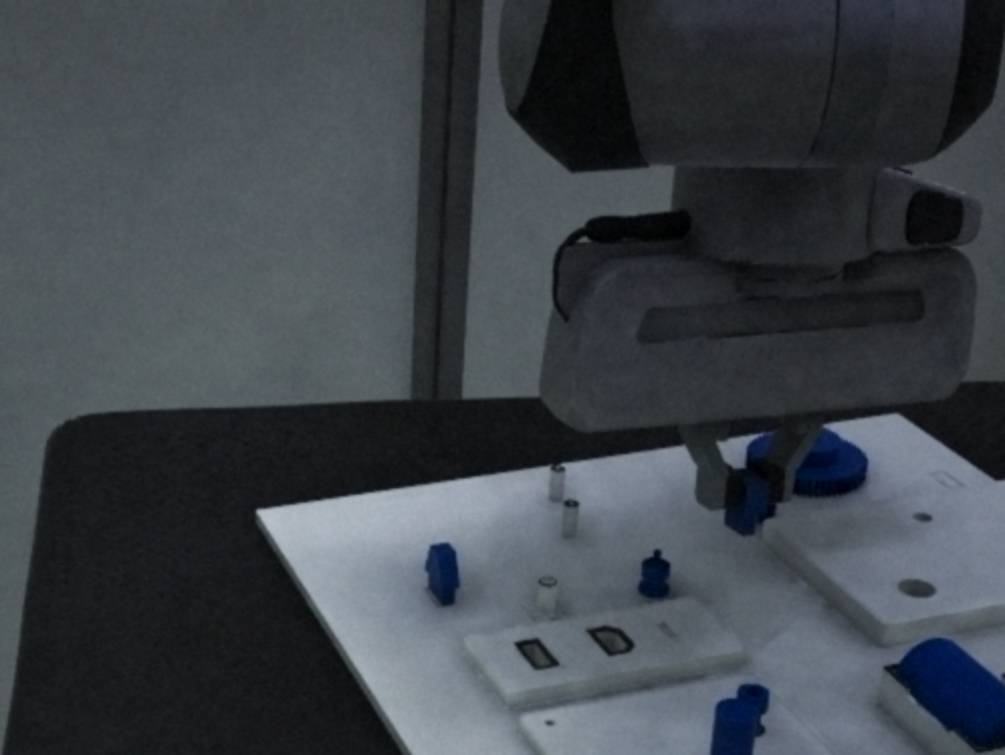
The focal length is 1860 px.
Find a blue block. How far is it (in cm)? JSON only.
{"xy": [436, 558], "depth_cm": 87.4}
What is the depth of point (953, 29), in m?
0.656
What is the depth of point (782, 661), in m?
0.834
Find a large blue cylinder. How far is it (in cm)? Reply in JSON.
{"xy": [971, 701], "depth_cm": 75.1}
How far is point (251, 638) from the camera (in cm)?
87.0
